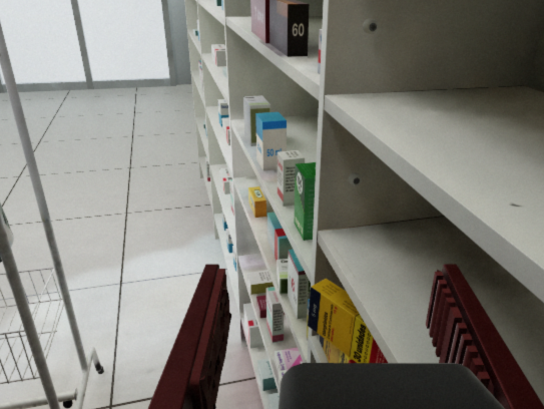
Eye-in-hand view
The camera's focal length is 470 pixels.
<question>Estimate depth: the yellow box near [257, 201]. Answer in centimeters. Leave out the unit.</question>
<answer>95.3</answer>
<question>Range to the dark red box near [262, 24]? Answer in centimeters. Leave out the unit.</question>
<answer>68.1</answer>
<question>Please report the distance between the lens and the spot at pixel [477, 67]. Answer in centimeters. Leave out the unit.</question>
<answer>45.1</answer>
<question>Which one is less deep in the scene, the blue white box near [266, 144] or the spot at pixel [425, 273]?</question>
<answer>spot at pixel [425, 273]</answer>
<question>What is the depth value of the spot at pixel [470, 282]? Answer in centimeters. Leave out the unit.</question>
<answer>41.0</answer>
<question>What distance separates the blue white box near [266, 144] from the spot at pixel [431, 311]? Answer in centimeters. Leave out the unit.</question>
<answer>67.7</answer>
